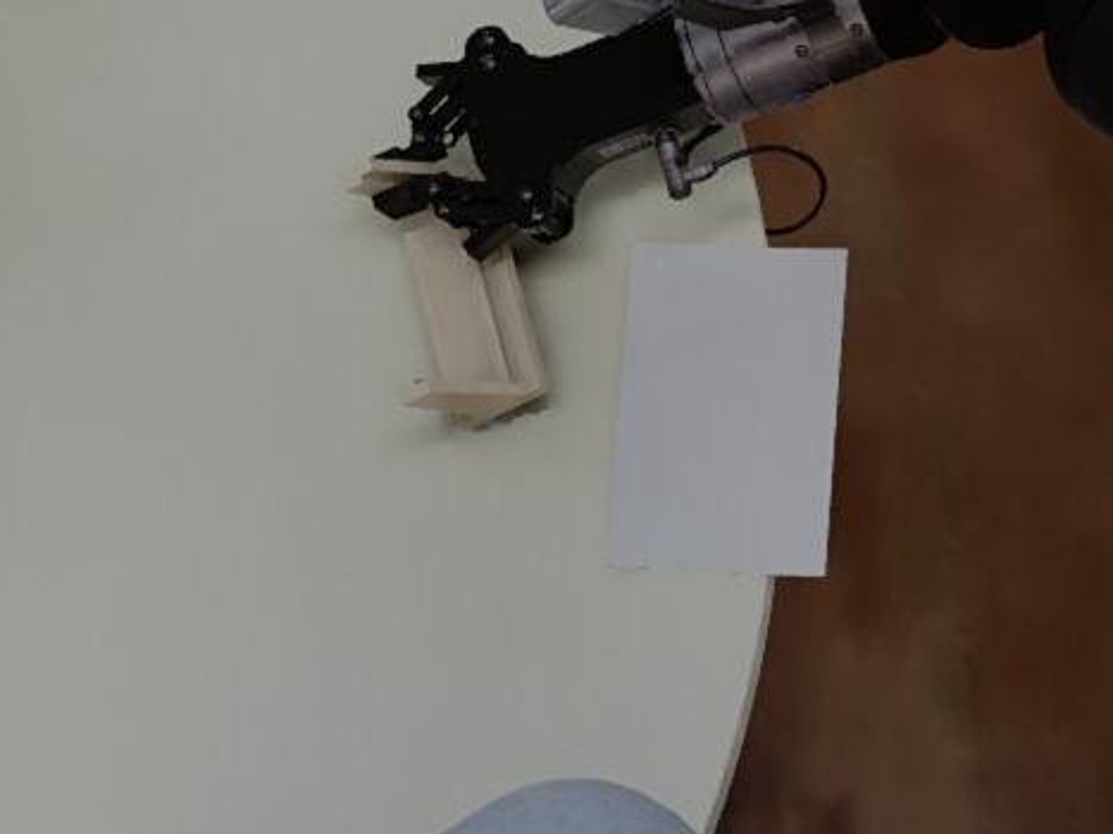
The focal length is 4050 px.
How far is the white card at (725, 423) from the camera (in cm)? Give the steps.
Physical size ≈ 13.9 cm
Edges: (715, 571), (738, 247)
Size in pixels = √((738 - 715)² + (571 - 247)²) = 325 px
Depth = focal length × physical size / size in pixels = 4050 × 13.9 / 325 = 173.2 cm
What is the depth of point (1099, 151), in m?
2.473
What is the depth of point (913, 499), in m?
2.428
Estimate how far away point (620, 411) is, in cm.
166.8
